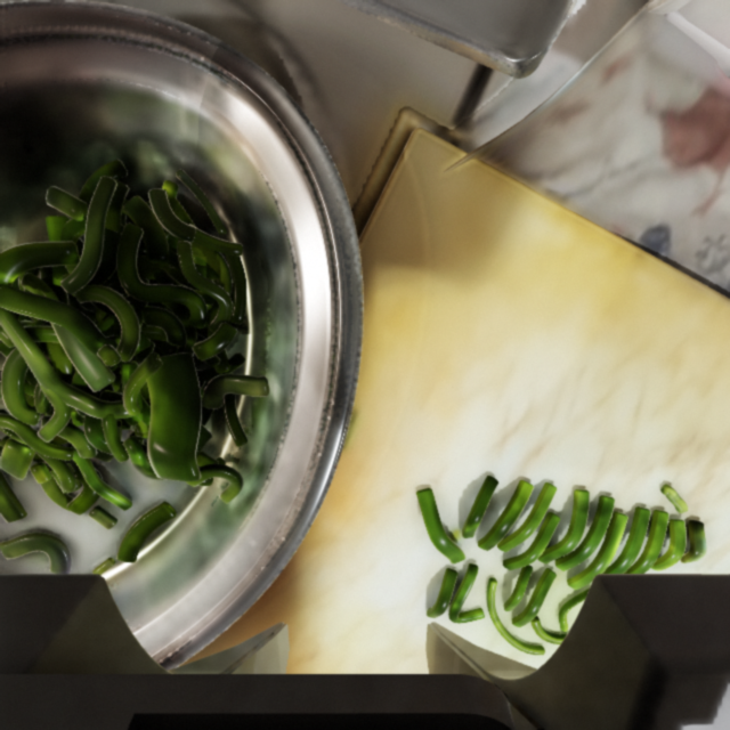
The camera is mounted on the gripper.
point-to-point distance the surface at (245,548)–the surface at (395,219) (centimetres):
15.6
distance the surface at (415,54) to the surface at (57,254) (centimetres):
15.5
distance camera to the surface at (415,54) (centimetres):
18.0
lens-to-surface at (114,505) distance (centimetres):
22.9
